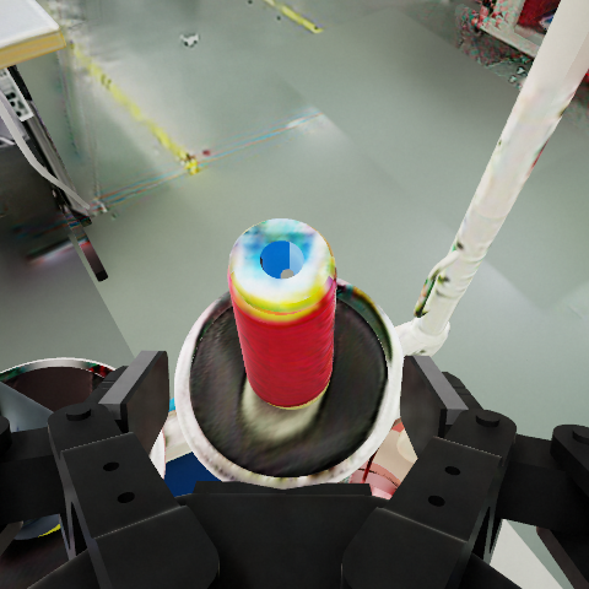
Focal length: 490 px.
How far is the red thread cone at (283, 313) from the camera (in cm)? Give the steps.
Physical span ≈ 4.1 cm
Edge pixels: (234, 311), (334, 316)
Apparent span = √((334 − 234)² + (316 − 311)²) = 100 px
Depth = focal length × physical span / apparent span = 490 × 4.1 / 100 = 20.1 cm
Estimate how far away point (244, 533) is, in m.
0.074
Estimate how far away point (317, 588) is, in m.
0.065
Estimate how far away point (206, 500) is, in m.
0.081
